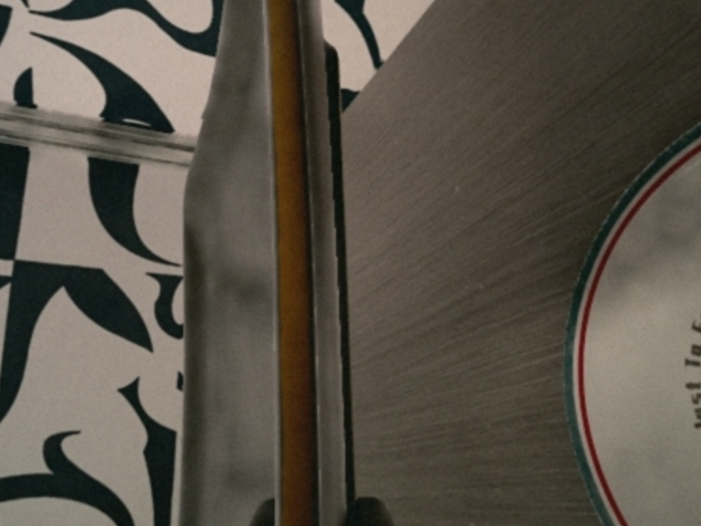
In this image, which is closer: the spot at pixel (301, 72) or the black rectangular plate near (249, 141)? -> The spot at pixel (301, 72).
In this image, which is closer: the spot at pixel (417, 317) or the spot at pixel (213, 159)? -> The spot at pixel (213, 159).
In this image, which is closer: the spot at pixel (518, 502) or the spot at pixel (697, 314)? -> The spot at pixel (697, 314).
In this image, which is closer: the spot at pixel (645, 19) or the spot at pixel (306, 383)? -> The spot at pixel (306, 383).
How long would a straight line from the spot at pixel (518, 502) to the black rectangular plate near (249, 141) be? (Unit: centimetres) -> 26.2 centimetres.
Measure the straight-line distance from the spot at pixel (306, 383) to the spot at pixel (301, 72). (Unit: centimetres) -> 4.1 centimetres.
